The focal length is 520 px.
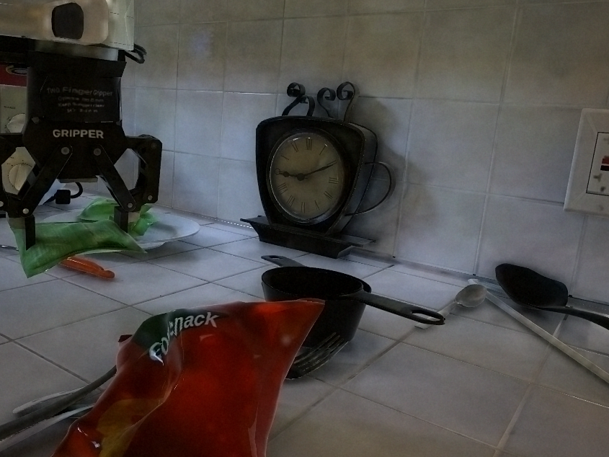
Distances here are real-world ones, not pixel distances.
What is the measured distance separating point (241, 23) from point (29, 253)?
21.99 inches

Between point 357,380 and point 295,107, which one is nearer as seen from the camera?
point 357,380

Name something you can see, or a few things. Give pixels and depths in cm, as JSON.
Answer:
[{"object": "black serving spoon", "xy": [527, 283], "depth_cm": 63.0}, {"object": "black clock", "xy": [320, 161], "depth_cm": 72.0}, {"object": "black container", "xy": [301, 280], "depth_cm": 49.5}, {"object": "green sachet", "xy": [98, 240], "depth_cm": 43.4}, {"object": "red chip bag", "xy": [217, 431], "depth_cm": 22.5}]

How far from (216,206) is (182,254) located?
0.237m

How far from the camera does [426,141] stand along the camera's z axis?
70.1 centimetres

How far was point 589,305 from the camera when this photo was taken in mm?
618

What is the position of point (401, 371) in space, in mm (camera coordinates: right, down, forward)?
(74, 111, 409)

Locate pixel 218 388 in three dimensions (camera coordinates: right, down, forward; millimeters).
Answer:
(-39, 73, 237)

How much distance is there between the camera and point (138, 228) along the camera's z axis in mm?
699

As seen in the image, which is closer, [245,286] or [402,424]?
[402,424]

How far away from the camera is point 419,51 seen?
692 mm

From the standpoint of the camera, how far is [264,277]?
0.464 m

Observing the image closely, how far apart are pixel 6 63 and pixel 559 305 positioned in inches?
23.28

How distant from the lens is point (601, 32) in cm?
58.2

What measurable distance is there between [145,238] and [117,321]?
0.286 metres

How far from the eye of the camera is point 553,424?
35.4 centimetres

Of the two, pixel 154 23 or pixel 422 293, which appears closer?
pixel 422 293

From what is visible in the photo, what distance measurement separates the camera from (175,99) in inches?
36.92
